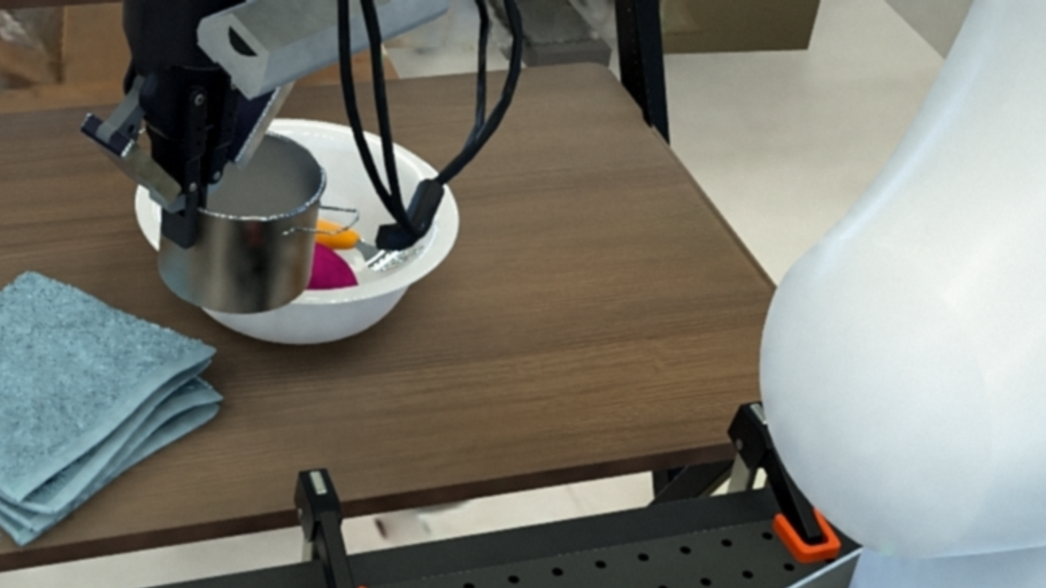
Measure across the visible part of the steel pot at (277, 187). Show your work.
Actual span ≈ 10.6 cm
Edges: (190, 301), (324, 168)
Apparent span = √((324 − 190)² + (301 − 168)²) = 189 px
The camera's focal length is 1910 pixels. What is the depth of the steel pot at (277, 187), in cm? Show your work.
Distance from the camera = focal length × actual span ÷ apparent span = 1910 × 10.6 ÷ 189 = 107.1 cm
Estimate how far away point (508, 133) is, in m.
1.44
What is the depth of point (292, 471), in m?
1.13
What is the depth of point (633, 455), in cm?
116.7
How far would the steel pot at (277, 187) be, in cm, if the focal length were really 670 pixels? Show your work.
Distance from the camera = focal length × actual span ÷ apparent span = 670 × 10.6 ÷ 189 = 37.6 cm
